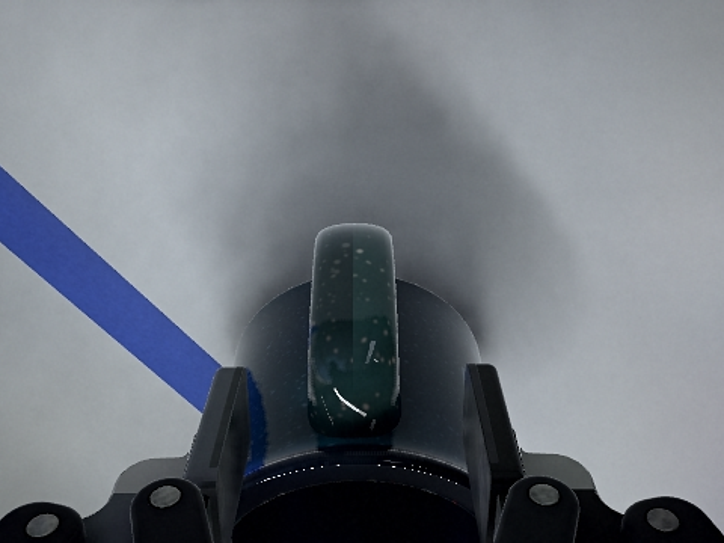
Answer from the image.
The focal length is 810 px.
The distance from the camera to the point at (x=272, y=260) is 29 centimetres.
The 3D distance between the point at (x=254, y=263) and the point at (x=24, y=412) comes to 12 centimetres.
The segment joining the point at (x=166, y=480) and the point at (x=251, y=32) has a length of 15 centimetres.
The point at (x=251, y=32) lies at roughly 24 centimetres from the camera.
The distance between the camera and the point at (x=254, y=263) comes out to 29 centimetres.
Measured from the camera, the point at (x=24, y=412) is 33 centimetres away.
